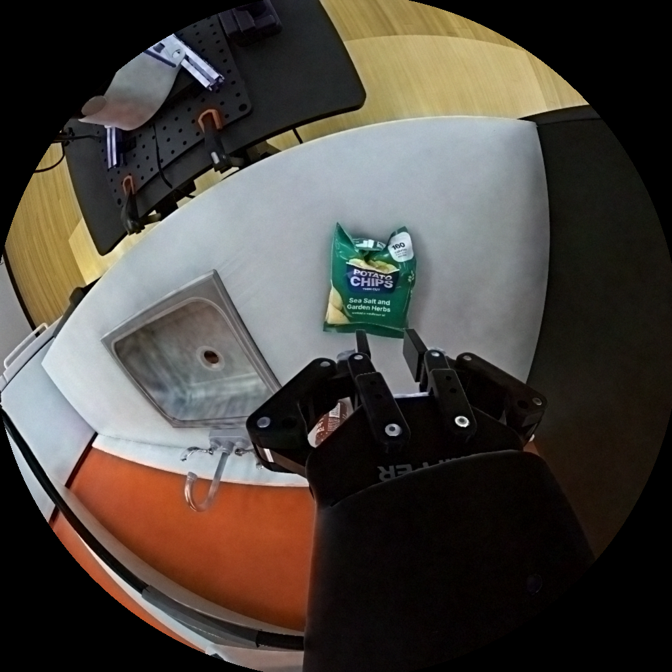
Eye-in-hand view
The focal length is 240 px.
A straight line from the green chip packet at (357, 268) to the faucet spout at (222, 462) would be 0.555 m long.
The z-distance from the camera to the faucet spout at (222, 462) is 0.492 m.
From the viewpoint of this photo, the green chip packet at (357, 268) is 0.257 m away.
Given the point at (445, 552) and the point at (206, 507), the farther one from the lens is the point at (206, 507).
